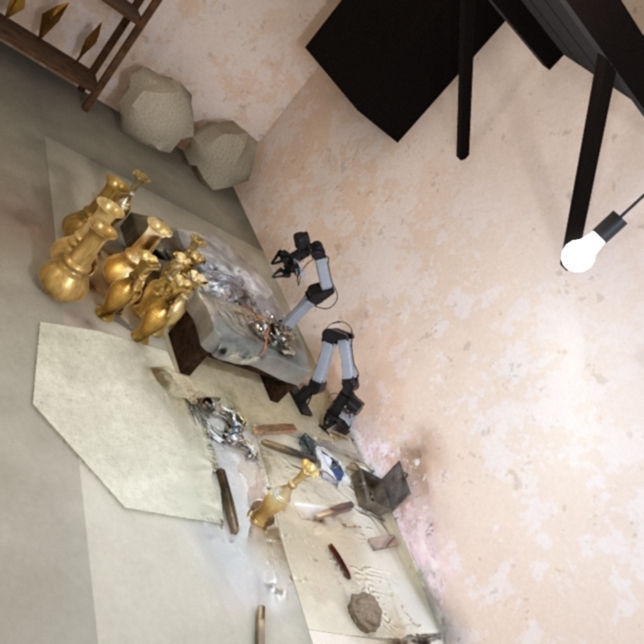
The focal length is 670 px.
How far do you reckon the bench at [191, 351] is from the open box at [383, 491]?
Around 1.08 meters.
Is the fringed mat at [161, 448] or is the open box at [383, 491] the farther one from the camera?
The open box.
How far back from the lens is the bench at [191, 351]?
Around 2.70 meters.
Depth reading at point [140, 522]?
Around 2.01 meters.
